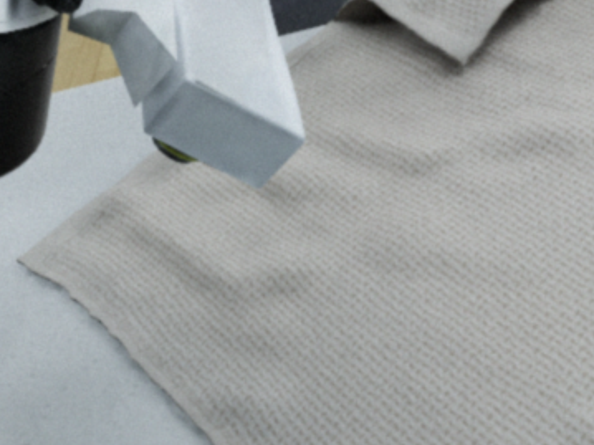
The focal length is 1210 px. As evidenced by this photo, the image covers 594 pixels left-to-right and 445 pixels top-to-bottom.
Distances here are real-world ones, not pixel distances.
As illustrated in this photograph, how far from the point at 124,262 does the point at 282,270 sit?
0.089 meters

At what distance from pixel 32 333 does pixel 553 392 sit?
249mm

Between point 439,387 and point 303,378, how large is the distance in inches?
2.24

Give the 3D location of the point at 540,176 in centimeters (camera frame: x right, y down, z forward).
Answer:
(10.7, -2.1, 54.8)

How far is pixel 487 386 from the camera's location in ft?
1.517

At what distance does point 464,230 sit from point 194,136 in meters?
0.247

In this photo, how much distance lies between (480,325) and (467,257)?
0.040m

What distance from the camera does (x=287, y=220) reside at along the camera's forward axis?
57.5 centimetres

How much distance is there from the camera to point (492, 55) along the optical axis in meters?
0.624

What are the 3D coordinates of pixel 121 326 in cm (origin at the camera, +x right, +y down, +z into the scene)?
(-8.0, 4.8, 54.9)

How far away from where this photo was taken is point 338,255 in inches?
21.46

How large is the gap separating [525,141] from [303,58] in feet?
0.527

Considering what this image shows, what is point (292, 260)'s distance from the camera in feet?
1.783

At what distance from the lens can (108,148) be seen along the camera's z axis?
0.679 meters

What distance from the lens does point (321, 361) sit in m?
0.497

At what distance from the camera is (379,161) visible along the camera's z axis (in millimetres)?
589

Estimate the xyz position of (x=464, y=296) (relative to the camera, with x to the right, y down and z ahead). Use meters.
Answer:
(0.068, 0.030, 0.503)

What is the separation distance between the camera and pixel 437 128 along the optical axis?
23.53 inches
